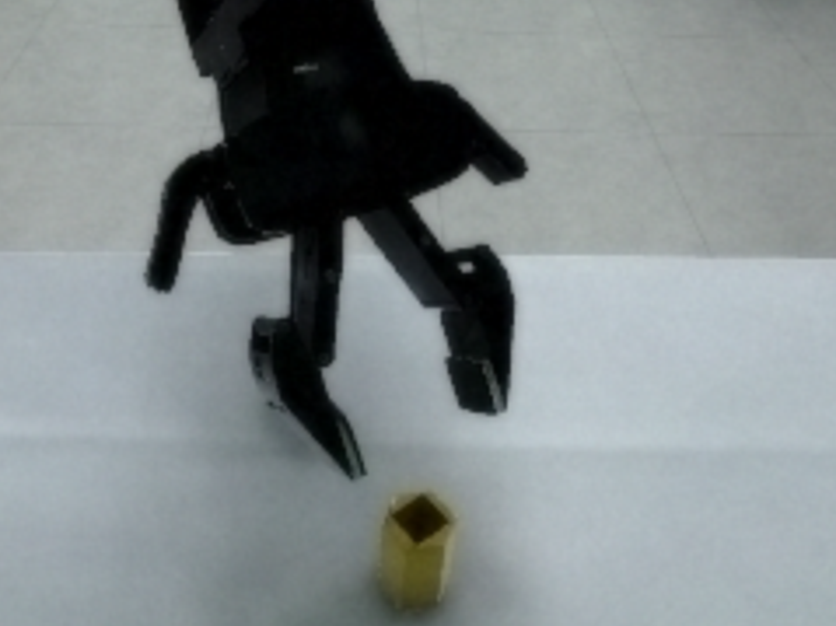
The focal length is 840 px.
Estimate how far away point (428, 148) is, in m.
0.28
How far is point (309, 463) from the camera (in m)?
0.40
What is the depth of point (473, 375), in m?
0.30
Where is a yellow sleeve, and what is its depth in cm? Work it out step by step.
Pixel: (404, 571)
Opposite edges: (413, 608), (422, 493)
Size in pixels = √((422 − 413)² + (608 − 493)²) = 115 px
Physical size ≈ 4.8 cm
Distance from the camera = focal length × physical size / size in pixels = 840 × 4.8 / 115 = 35.1 cm
